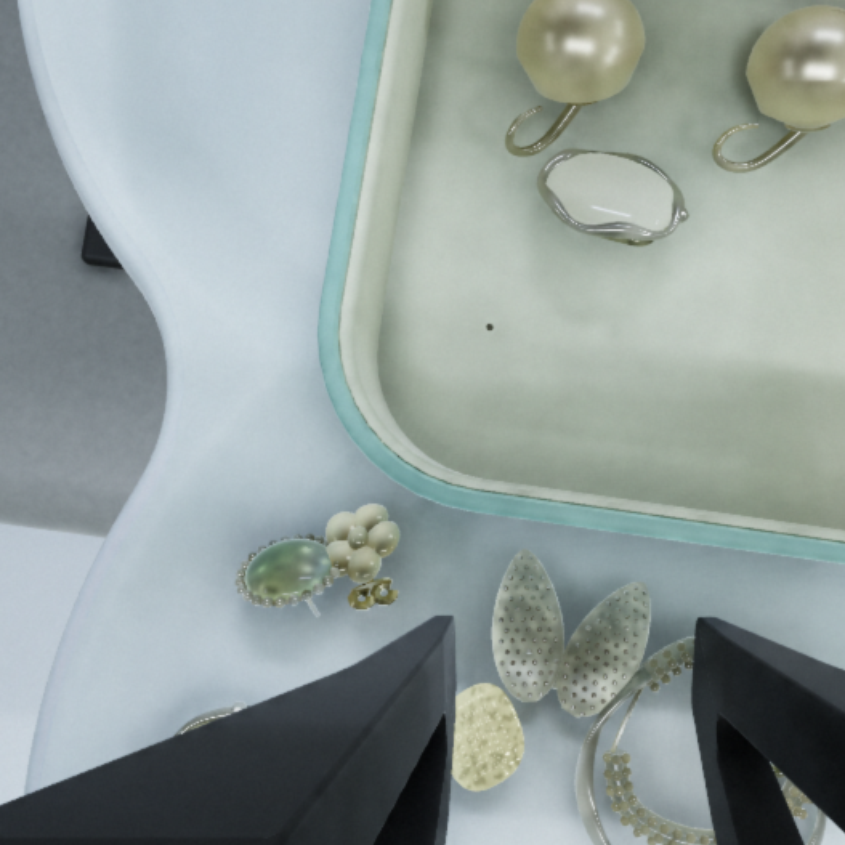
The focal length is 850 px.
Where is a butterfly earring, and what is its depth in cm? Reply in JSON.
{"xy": [600, 642], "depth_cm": 13.4}
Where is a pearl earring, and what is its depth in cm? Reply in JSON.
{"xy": [586, 66], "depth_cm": 12.5}
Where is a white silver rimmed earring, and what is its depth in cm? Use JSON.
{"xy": [586, 193], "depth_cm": 12.9}
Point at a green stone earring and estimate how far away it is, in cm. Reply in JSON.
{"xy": [274, 576], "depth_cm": 13.1}
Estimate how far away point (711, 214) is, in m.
0.140
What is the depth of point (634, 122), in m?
0.141
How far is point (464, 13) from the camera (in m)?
0.143
